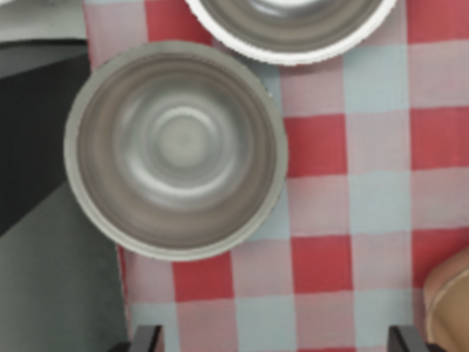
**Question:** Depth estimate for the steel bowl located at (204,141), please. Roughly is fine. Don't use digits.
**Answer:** Forty-eight centimetres

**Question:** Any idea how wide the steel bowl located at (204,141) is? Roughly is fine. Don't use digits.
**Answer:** Thirteen centimetres

